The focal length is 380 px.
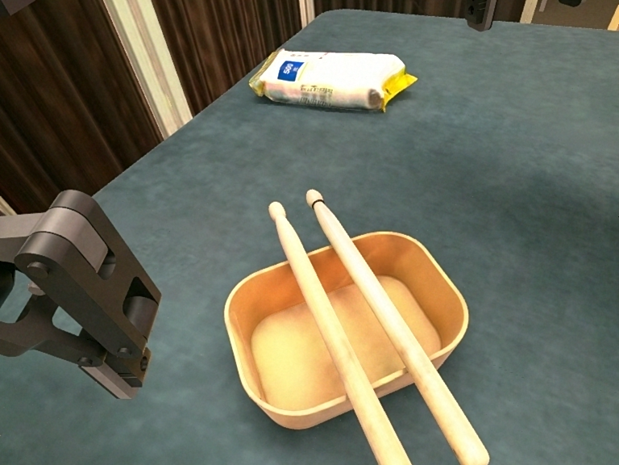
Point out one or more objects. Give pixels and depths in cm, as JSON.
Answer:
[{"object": "drumstick", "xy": [426, 376], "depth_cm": 22.2}]

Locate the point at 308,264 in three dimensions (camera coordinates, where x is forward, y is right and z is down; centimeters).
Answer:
(28.8, -0.1, 2.4)

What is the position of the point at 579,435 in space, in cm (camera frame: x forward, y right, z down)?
(25.6, 18.1, 13.6)

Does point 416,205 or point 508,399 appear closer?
point 508,399

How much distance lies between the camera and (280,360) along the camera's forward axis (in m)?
0.303

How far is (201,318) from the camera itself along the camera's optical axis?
0.344 metres

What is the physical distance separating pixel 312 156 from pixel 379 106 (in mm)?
136

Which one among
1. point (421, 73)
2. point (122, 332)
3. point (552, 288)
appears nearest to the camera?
point (122, 332)

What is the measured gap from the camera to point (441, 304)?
0.973ft

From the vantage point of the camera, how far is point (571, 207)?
0.396m

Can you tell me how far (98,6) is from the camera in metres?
0.487

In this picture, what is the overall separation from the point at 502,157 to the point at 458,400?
1.009 ft

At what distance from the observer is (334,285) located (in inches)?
13.33

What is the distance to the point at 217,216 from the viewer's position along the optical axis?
0.434 m

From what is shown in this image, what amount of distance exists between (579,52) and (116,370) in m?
0.790

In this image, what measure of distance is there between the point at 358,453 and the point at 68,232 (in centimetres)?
23.9

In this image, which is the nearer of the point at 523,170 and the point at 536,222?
the point at 536,222

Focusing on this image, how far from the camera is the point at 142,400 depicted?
0.978 ft
